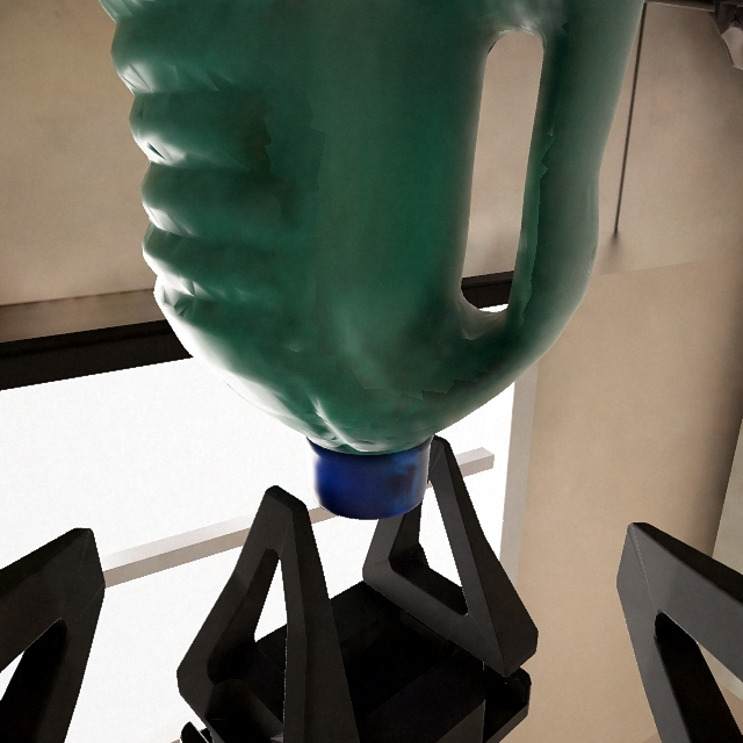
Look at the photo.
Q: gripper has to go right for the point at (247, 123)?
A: no
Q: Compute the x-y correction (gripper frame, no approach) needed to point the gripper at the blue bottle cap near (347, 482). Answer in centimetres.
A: Move the gripper 0.3 centimetres to the left and 2.0 centimetres down.
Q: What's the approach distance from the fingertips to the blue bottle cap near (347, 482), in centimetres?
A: Roughly 4.8 centimetres ahead of the tips.
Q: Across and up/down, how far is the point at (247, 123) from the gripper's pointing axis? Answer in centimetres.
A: In gripper coordinates, pointing the fingers straight at the point at (247, 123) calls for a shift of 1.8 centimetres to the left and 6.6 centimetres up.
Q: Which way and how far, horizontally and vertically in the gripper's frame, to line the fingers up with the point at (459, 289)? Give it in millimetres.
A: To line the gripper up with the point at (459, 289) in its own frame, it should move 24 millimetres to the right and 23 millimetres up.
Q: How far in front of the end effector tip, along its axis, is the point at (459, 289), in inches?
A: That'd be 2.7 inches.
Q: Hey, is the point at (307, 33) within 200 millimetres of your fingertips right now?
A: yes
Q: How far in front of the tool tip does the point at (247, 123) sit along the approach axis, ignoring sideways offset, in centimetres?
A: Roughly 2.6 centimetres.
